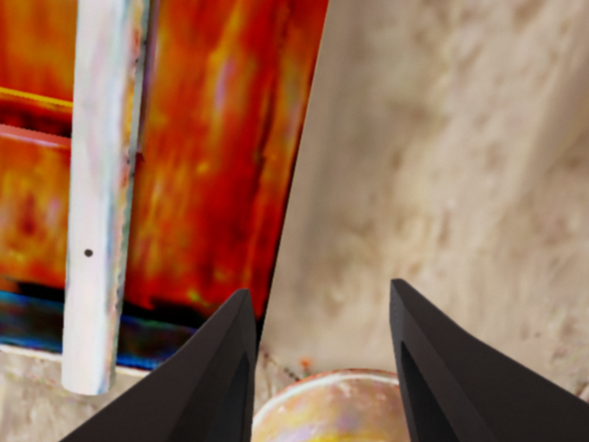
In the wrist camera, up or down from the end effector centerline, how far is the spot at (13, 105)?
1) 1.2 inches up
2) 1.2 inches down
1
Relative to the gripper, how far over to the left or right is the grey metal strip at (96, 294)?
1) 2.9 inches to the right
2) 2.9 inches to the left
2
Seen from my wrist camera, is the spot at (120, 341) above or below my line, and how far?
1) 1.9 inches down
2) 1.9 inches up
1
